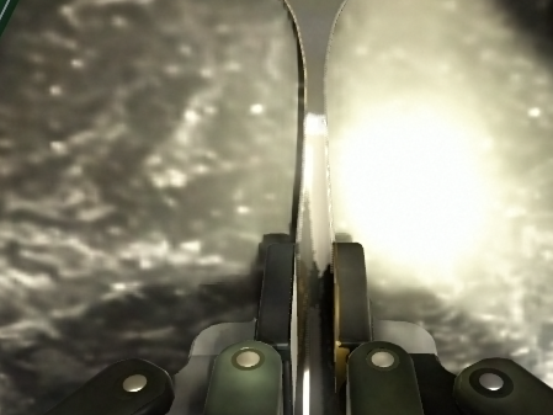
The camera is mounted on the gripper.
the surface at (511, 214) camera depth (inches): 6.6
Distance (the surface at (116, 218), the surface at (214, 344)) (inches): 2.2
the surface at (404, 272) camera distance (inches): 6.7
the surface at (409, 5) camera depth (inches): 6.5
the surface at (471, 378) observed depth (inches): 4.4
